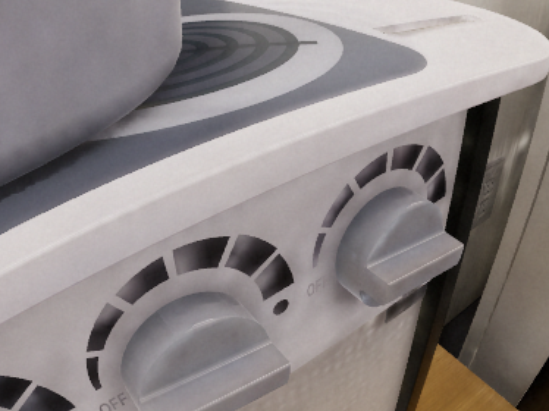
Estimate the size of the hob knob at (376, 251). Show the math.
True size ≈ 4.0 cm
Endpoints: (336, 275), (441, 215)
Size in pixels = √((441 − 336)² + (275 − 215)²) = 121 px
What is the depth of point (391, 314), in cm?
19.8
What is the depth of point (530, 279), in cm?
60.7
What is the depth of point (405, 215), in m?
0.13
